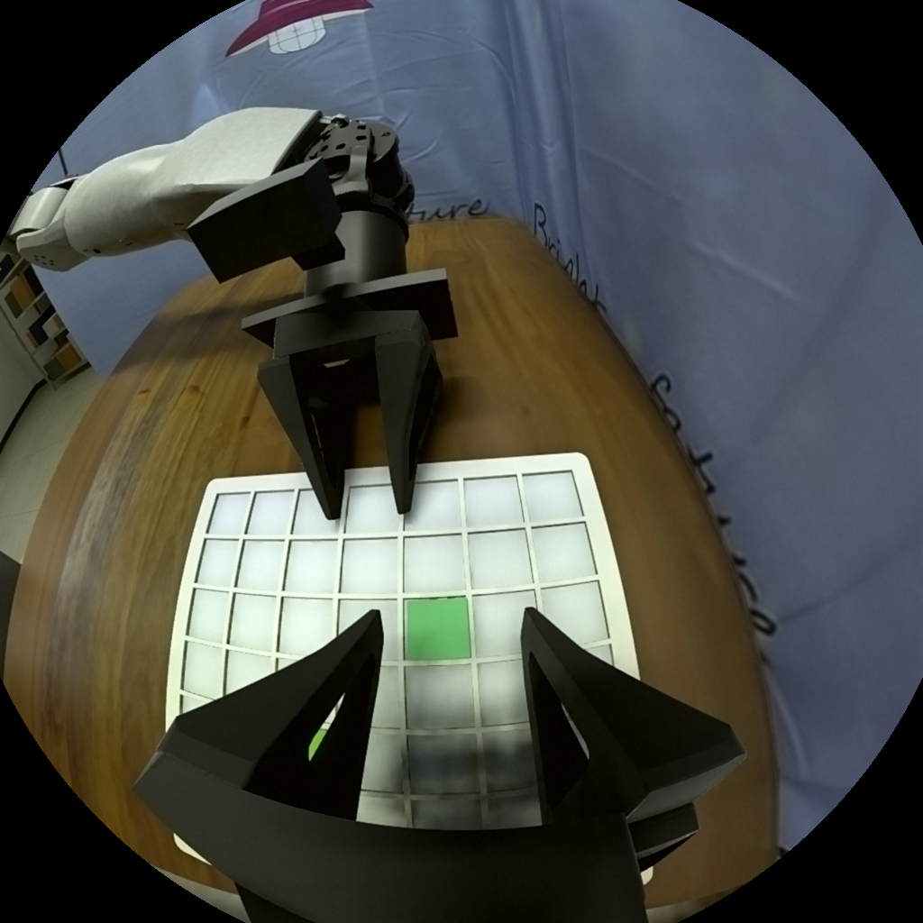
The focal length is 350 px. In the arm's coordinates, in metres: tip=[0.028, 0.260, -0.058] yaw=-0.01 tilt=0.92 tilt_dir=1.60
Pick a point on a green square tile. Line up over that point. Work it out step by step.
Green square tile: pixel (434, 632)
Where the gripper would land: (456, 635)
Error right in the image ~ -0.009 m
Error up in the image ~ 0.002 m
Image right, in the arm's axes = (cos(yaw), sin(yaw)) = (cos(-0.01), sin(-0.01)) = (1.000, -0.010)
Image up, in the arm's axes = (-sin(yaw), cos(yaw)) = (0.010, 1.000)
Move = error right * image right + error up * image up = -0.009 * (1.000, -0.010) + 0.002 * (0.010, 1.000) = (-0.009, 0.002) m
Goal = tip + move = (0.028, 0.260) + (-0.009, 0.002) = (0.019, 0.262) m
Length of the move = sqrt((-0.009)**2 + 0.002**2) = 0.009 m
Lined up already (within 0.02 m)? 0.009 < 0.02, so yes
